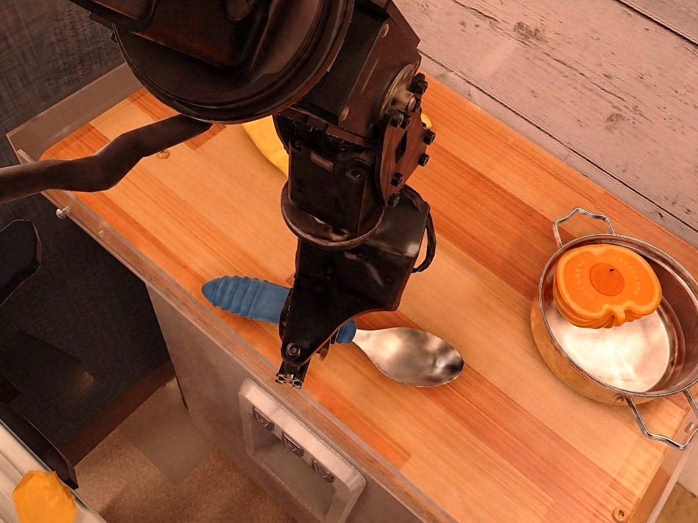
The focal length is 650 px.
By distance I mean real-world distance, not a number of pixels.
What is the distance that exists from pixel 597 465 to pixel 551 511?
0.037 metres

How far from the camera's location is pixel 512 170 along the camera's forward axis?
17.13 inches

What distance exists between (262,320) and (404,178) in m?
0.125

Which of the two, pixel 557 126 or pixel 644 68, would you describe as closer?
pixel 644 68

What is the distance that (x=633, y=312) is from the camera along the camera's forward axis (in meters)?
0.353

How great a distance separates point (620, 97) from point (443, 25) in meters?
0.127

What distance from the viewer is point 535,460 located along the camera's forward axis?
1.104 ft

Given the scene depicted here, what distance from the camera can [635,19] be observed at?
348 millimetres

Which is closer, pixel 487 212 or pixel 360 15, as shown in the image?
pixel 360 15

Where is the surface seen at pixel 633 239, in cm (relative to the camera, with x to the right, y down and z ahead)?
(16.5, -1.3, 37.7)

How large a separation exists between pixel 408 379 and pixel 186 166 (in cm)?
19.7

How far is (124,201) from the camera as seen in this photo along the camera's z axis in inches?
15.41

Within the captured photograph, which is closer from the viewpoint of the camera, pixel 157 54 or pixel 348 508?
pixel 157 54

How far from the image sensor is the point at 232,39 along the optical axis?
0.105 metres

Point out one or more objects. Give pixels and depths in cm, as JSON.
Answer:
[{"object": "orange pumpkin", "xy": [598, 284], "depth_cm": 35.7}, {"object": "spoon", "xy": [405, 348], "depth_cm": 33.8}]

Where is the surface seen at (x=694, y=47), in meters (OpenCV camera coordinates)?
(0.179, -0.111, 0.336)

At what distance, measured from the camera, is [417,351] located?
338 millimetres

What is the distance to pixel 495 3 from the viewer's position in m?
0.398
